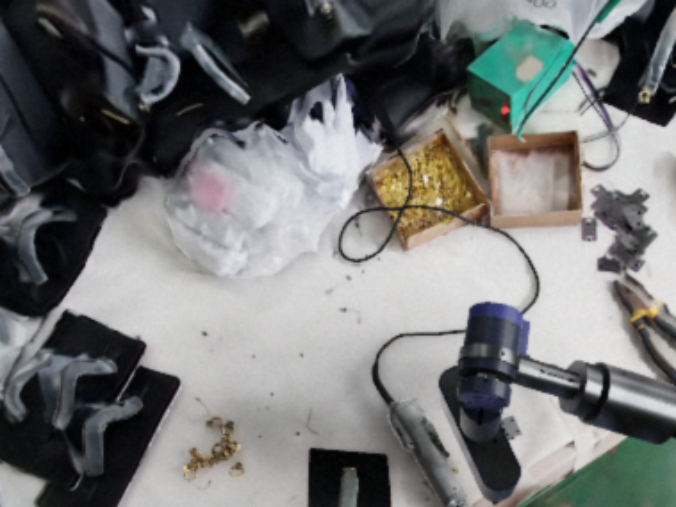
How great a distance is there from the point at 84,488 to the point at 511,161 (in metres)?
0.799

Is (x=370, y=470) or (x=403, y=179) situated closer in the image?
(x=370, y=470)

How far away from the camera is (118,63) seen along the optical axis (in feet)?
4.914

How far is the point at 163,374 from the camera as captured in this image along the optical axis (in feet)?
4.784

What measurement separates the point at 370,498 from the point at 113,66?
730 millimetres

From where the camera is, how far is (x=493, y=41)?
62.45 inches

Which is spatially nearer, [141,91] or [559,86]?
[141,91]

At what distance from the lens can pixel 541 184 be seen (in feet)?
4.991

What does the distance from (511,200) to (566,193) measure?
0.287ft

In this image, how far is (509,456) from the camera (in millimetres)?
1140

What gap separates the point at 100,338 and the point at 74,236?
0.618 ft

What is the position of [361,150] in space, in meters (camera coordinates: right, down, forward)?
(0.037, -0.159, 1.538)

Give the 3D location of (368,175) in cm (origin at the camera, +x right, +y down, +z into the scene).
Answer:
(4.8, -12.0, 153.0)

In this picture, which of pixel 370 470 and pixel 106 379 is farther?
pixel 106 379

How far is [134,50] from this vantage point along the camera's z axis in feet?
5.037

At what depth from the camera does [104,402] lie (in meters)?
1.442

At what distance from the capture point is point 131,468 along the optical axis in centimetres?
139.6
